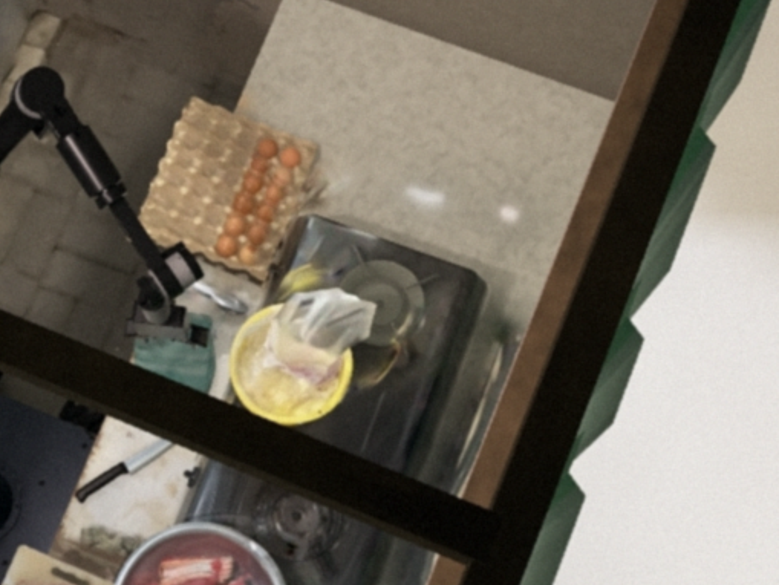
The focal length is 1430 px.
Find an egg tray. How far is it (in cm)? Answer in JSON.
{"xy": [190, 160], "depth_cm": 289.3}
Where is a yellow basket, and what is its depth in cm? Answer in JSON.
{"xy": [236, 349], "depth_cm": 258.3}
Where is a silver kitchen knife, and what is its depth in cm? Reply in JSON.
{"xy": [138, 464], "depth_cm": 275.5}
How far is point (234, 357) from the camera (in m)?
2.58
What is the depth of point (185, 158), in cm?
290.1
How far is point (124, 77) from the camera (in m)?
3.65
